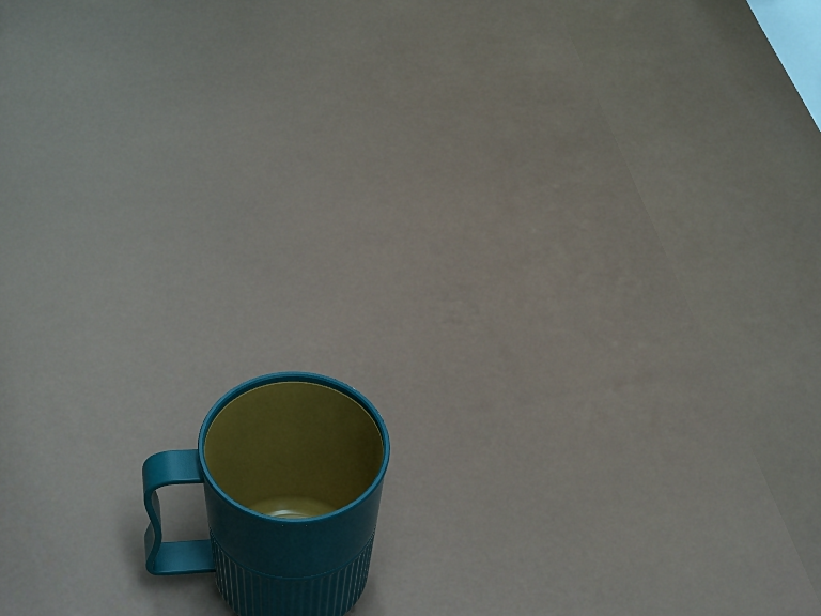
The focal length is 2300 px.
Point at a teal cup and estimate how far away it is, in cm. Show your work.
Position in the image: (318, 490)
Opposite edges: (143, 493), (381, 493)
Span in the image = 381 - 143 = 238 px
Real span ≈ 10.5 cm
Depth = focal length × real span / span in the image = 2300 × 10.5 / 238 = 101.5 cm
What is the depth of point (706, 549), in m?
1.110
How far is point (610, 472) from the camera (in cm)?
113.8
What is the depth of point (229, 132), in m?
1.282
